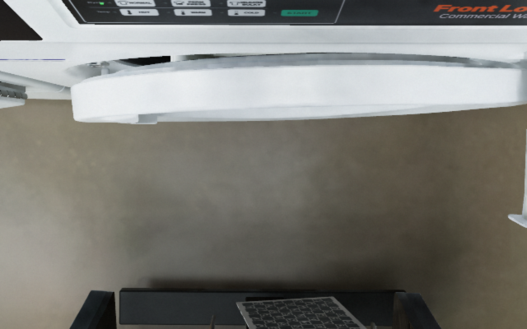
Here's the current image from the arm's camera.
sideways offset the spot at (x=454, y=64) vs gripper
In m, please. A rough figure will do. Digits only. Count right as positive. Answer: 0.18
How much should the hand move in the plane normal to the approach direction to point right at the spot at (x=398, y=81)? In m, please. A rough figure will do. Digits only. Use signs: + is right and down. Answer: (0.12, -0.04)
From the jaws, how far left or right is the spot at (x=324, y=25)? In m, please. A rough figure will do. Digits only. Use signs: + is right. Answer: 0.04
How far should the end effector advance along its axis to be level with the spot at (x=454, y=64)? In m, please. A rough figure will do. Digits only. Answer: 0.40
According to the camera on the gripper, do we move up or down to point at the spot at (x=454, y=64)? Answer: up
